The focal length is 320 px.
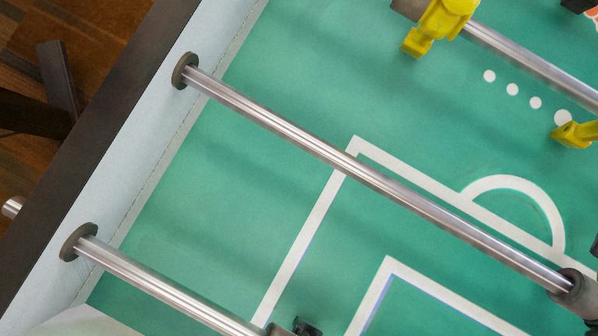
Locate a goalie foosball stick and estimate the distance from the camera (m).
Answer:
[177,294], 0.232 m

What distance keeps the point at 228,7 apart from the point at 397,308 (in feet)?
1.05

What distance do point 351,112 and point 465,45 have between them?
5.73 inches

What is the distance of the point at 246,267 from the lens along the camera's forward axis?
1.040 feet

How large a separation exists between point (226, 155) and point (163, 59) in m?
0.12

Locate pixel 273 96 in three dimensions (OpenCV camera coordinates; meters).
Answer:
(-0.027, -0.073, 0.330)

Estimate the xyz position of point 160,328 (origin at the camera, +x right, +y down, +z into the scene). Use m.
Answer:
(-0.132, 0.153, 0.308)

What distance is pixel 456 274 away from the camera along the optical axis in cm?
33.0

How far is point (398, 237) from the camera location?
1.078 ft

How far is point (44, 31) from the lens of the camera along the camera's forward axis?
1.05 metres

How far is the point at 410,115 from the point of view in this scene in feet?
1.11

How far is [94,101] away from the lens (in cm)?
21.1

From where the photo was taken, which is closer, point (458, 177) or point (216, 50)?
point (216, 50)

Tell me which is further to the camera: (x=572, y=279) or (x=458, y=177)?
(x=458, y=177)

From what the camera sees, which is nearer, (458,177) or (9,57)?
(458,177)

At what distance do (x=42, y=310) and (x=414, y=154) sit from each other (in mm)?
348

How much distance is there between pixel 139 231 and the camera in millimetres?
313

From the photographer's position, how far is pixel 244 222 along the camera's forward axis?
1.049ft
